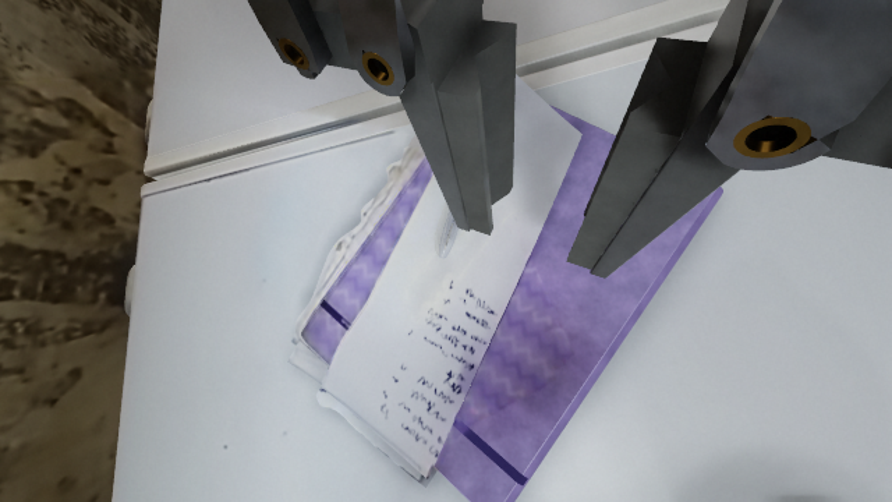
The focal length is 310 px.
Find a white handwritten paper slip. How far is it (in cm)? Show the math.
Location: (409, 378)
Edges: (397, 242), (511, 294)
Size in pixels = sqrt((511 - 397)^2 + (294 - 242)^2) = 125 px
True size ≈ 7.6 cm
Depth = focal length * true size / size in pixels = 310 * 7.6 / 125 = 18.8 cm
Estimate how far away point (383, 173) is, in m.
0.241
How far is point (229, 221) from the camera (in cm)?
26.3
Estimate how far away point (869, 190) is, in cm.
17.2
